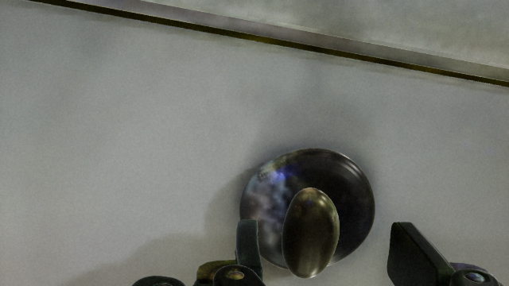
### How far is point x=425, y=168 in front of your fingers, counting only the gripper's forward direction?
0.9 in

### From the fingertips, how far forward (along the gripper axis) is point x=487, y=30?
0.4 in

### Is point x=502, y=269 still farther away than 2 in along the line the tool tip is pointing? Reply YES or NO.
NO

### wrist view, fingers at point x=425, y=168, up or down?
up

### Which way, up or down in the wrist camera picture, should the jaws move so they point straight at point x=487, y=30?
up

### Estimate the left/right move needed to align the gripper with point x=487, y=30.
right: 2.3 in

### Relative to the claw's center line in the wrist camera, how far up or down is point x=502, y=269?
down: 1.0 in

